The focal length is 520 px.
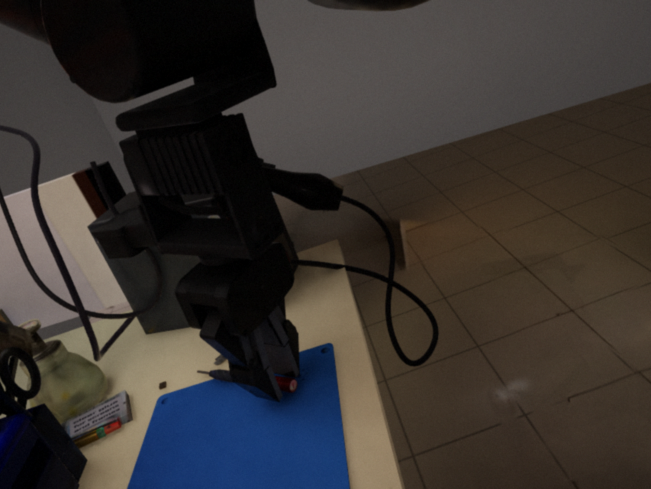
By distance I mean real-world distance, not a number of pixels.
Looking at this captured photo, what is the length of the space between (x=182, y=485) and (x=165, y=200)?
0.748ft

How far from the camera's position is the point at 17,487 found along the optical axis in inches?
15.98

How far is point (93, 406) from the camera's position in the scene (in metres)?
0.549

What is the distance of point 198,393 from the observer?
0.520 m

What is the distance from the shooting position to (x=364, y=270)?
66.0 cm

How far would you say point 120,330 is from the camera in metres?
0.659

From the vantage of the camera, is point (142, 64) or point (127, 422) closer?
point (142, 64)

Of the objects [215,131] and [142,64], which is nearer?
[142,64]

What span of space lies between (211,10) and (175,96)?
70mm

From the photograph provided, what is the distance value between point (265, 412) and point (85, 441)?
0.187m

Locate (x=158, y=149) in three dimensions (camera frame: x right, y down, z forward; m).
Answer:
(-0.113, -0.064, 0.354)

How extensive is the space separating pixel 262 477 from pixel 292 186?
0.364m

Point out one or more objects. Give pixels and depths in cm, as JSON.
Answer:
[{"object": "black scissors", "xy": [1, 370], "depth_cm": 42.3}, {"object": "glue package", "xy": [75, 425], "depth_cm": 53.0}, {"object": "black hot air gun", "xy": [307, 192], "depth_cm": 65.5}]

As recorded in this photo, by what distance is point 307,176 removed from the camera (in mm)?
662

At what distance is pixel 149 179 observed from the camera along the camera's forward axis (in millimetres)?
374

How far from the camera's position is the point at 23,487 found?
1.350 feet

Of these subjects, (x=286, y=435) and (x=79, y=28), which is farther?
(x=286, y=435)

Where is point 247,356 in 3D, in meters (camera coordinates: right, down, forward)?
(-0.064, 0.091, 0.425)
